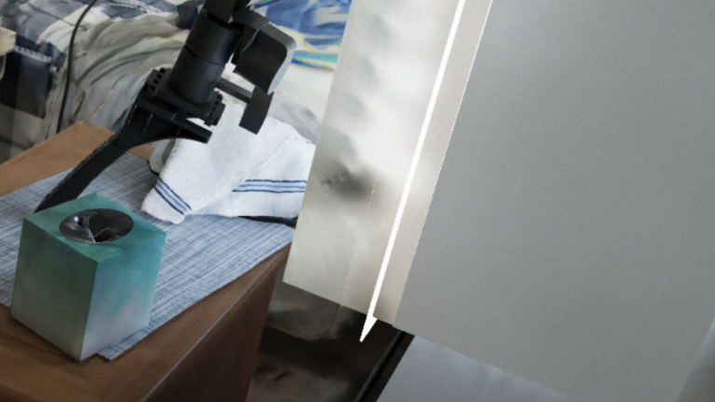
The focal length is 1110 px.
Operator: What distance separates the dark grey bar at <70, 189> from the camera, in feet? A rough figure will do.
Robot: 5
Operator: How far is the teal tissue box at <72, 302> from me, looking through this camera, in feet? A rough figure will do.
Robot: 4
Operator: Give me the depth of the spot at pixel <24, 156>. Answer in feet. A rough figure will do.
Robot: 5
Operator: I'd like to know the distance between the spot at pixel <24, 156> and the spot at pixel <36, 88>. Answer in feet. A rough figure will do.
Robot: 2
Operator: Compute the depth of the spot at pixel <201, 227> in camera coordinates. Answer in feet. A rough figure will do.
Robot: 5
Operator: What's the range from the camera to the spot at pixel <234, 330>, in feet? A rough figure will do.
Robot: 5
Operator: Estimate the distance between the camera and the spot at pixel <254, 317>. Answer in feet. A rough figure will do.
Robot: 5
